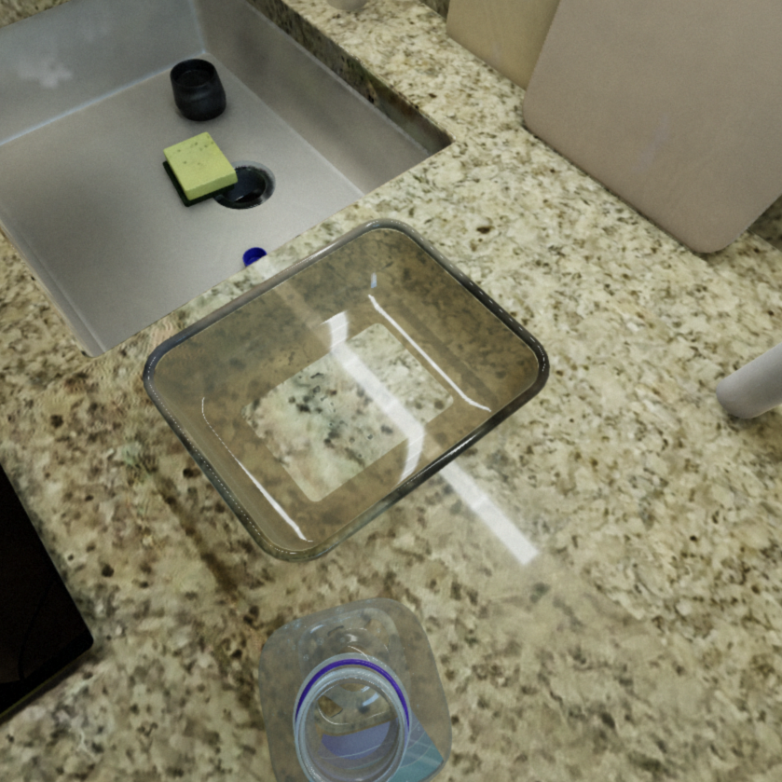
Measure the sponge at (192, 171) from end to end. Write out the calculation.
Physical size ≈ 7.9 cm
Edges: (171, 180), (226, 157)
Size in pixels = √((226 − 171)² + (180 − 157)²) = 60 px
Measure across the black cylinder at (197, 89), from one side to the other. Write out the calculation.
Physical size ≈ 6.8 cm
Edges: (173, 96), (221, 84)
Size in pixels = √((221 − 173)² + (96 − 84)²) = 49 px
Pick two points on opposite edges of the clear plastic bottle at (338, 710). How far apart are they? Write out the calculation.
Physical size ≈ 5.9 cm
Edges: (266, 731), (440, 681)
Size in pixels = √((440 − 266)² + (731 − 681)²) = 181 px
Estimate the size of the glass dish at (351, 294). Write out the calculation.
Physical size ≈ 21.1 cm
Edges: (206, 476), (472, 280)
Size in pixels = √((472 − 206)² + (476 − 280)²) = 330 px
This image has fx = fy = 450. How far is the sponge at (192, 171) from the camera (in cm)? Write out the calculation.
Distance = focal length × physical size ÷ size in pixels = 450 × 7.9 ÷ 60 = 59.2 cm
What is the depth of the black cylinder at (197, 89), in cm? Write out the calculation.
Distance = focal length × physical size ÷ size in pixels = 450 × 6.8 ÷ 49 = 62.4 cm
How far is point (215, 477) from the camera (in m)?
0.253
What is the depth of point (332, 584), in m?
0.287
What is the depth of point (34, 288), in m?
0.367
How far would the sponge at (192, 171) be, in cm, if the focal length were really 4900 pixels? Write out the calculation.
Distance = focal length × physical size ÷ size in pixels = 4900 × 7.9 ÷ 60 = 645.2 cm
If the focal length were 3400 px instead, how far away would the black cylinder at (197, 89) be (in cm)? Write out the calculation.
Distance = focal length × physical size ÷ size in pixels = 3400 × 6.8 ÷ 49 = 471.8 cm
